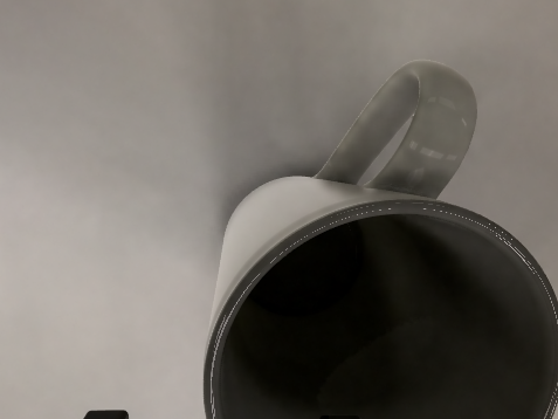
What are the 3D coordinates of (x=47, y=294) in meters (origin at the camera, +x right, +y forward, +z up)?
(-0.112, 0.220, -0.041)

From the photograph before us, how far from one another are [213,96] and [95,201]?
0.242ft

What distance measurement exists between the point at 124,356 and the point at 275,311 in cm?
8.0

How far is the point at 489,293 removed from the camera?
13.1cm

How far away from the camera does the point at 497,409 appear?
0.415ft

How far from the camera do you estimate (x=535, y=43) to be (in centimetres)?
23.4

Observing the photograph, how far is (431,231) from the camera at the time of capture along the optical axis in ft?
0.464

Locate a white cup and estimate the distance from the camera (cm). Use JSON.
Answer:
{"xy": [366, 303], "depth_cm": 20.6}

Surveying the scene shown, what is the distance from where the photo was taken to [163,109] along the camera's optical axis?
0.213 m

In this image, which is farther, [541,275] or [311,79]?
[311,79]

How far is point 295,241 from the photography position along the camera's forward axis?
9.8 cm

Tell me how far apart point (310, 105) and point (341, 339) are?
10.7 cm

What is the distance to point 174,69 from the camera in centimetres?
21.1

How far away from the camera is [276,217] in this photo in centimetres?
12.4

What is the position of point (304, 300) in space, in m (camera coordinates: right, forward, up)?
(0.012, 0.226, -0.043)

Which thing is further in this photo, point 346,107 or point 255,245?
point 346,107

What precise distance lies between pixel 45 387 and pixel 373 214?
0.677ft

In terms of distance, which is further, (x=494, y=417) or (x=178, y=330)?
(x=178, y=330)
